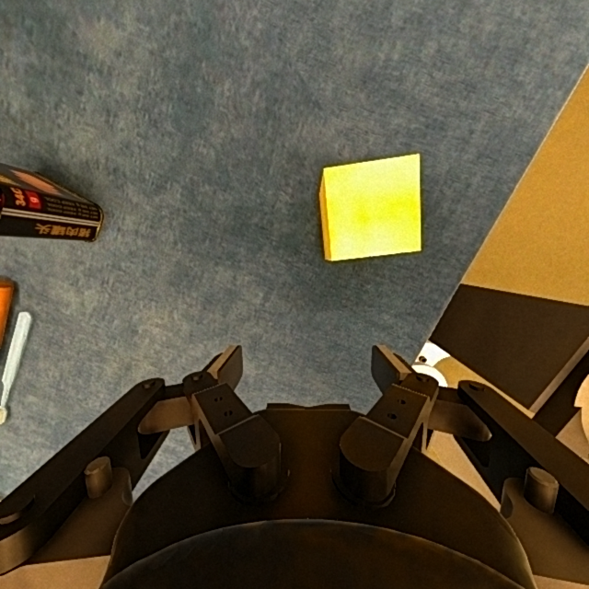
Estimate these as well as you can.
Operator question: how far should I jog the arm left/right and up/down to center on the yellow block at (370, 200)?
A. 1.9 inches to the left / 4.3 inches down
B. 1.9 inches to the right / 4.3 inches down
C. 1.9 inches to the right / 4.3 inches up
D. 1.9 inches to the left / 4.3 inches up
C
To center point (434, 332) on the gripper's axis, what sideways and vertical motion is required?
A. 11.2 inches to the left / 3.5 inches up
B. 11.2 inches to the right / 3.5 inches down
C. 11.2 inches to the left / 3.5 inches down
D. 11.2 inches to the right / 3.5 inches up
B
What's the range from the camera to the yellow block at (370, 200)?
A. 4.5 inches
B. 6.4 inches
B
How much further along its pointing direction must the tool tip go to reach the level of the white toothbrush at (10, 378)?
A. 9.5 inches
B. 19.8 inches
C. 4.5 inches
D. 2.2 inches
C
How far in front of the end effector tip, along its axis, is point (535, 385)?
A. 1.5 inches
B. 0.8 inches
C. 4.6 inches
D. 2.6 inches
C
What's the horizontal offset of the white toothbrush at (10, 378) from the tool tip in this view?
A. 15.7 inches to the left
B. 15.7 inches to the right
A
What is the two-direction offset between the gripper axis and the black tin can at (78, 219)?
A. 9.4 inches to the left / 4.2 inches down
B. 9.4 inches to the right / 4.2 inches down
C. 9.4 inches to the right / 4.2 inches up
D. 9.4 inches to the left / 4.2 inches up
D
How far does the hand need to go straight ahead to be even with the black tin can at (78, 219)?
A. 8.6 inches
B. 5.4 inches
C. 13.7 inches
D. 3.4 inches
D
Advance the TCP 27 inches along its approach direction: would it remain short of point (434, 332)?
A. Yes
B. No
B
